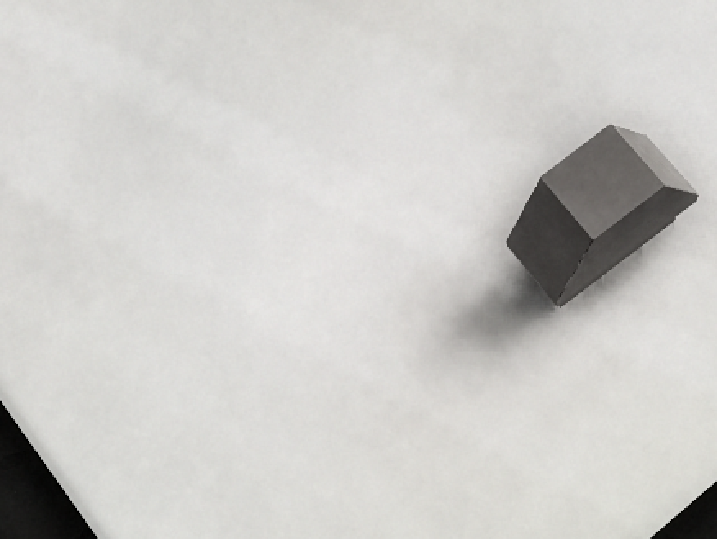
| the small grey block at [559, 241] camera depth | 13.9 cm |
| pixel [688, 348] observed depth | 15.4 cm |
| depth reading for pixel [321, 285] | 16.4 cm |
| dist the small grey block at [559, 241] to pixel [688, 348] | 2.7 cm |
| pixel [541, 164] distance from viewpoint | 16.3 cm |
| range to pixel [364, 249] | 16.5 cm |
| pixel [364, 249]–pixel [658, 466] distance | 4.7 cm |
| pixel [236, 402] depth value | 16.3 cm |
